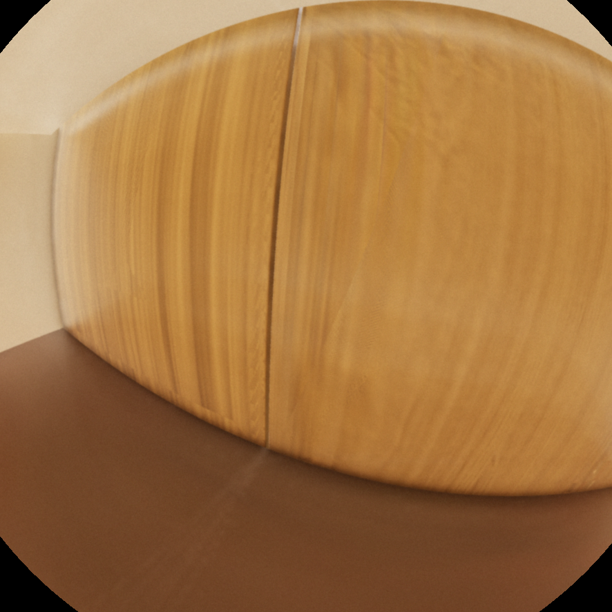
> What distance is the surface at (x=519, y=90) from the camera at?
[A] 8 cm
[B] 14 cm
A
> What depth would a depth sensor at the camera report for the surface at (x=93, y=394)?
[A] 23 cm
[B] 48 cm
A
> Say how far the surface at (x=551, y=307) is from the surface at (x=167, y=446).
[A] 59 cm
[B] 16 cm
[C] 114 cm
[D] 31 cm
D
> What is the depth value of the surface at (x=459, y=56)?
[A] 5 cm
[B] 9 cm
[C] 18 cm
B
> How far apart, point to point, are the surface at (x=93, y=394) and the surface at (x=459, y=56)?
[A] 98 cm
[B] 30 cm
[C] 44 cm
[D] 66 cm
C
> Which one is farther, camera-wise: the surface at (x=167, y=446) or the surface at (x=551, y=307)?
[A] the surface at (x=551, y=307)
[B] the surface at (x=167, y=446)
B
> Please report the distance between the lens and the surface at (x=325, y=570).
[A] 11 cm
[B] 23 cm
[C] 6 cm
[D] 3 cm
A
> Give the 3D distance separating the surface at (x=519, y=90) and the surface at (x=325, y=570).
[A] 31 cm
[B] 17 cm
[C] 60 cm
[D] 113 cm
A
